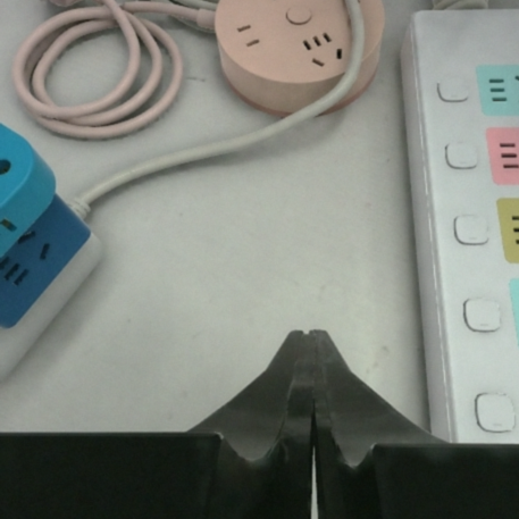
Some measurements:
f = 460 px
the spot at x=93, y=178 L-R distance from jaws: 125 mm to the left.
the spot at x=57, y=325 side-to-side offset from the jaws: 129 mm to the left.
the spot at x=319, y=128 lateral position vs fingertips: 9 mm to the right.
